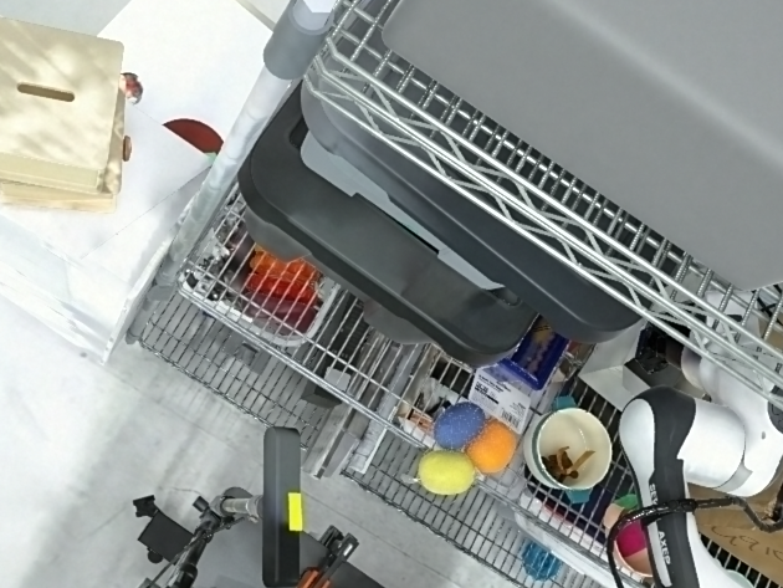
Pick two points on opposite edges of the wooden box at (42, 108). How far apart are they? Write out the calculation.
True span ≈ 20.1 cm
Opposite edges: (29, 183), (57, 28)
Span in pixels = √((57 − 29)² + (183 − 28)²) = 158 px
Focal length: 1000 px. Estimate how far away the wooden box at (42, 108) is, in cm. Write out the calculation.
Distance from the camera = focal length × true span ÷ span in pixels = 1000 × 20.1 ÷ 158 = 127.2 cm
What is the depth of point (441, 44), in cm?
65.8
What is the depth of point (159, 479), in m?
2.159
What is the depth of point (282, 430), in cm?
111.4
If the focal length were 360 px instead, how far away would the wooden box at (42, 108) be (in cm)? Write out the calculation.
Distance from the camera = focal length × true span ÷ span in pixels = 360 × 20.1 ÷ 158 = 45.8 cm
